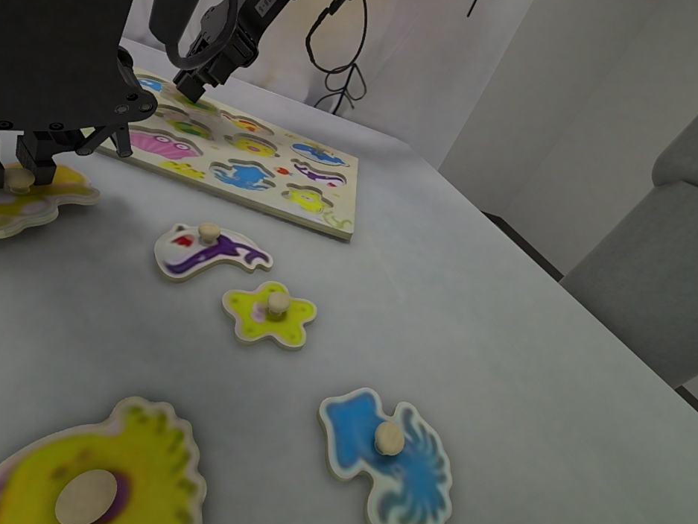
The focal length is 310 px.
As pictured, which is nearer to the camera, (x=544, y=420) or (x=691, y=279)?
(x=544, y=420)

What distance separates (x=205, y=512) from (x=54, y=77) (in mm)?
158

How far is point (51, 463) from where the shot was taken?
8.9 cm

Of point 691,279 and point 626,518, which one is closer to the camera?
point 626,518

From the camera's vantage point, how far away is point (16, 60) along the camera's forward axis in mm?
101

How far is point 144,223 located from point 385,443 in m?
0.18

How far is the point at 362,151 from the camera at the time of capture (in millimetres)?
524

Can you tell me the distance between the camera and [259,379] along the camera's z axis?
0.14 m

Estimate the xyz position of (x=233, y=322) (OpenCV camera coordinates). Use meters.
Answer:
(-0.058, 0.031, 0.156)

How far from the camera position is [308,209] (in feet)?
0.89

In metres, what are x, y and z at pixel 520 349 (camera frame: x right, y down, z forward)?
(0.131, 0.067, 0.235)

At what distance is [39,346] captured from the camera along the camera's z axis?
0.379 feet

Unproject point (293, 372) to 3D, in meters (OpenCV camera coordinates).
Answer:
(-0.027, 0.053, 0.147)

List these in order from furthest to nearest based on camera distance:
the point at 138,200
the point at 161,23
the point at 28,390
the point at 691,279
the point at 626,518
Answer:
the point at 691,279, the point at 138,200, the point at 626,518, the point at 28,390, the point at 161,23

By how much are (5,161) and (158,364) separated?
173mm

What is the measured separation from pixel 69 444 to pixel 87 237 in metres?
0.11

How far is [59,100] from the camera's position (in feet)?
0.40

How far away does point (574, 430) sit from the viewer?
0.19m

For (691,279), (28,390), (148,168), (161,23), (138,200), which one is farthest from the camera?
(691,279)

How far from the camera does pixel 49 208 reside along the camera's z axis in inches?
6.05

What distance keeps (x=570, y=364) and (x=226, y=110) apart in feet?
1.49

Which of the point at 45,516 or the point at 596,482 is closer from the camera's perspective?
the point at 45,516

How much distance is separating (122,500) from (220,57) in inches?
11.73
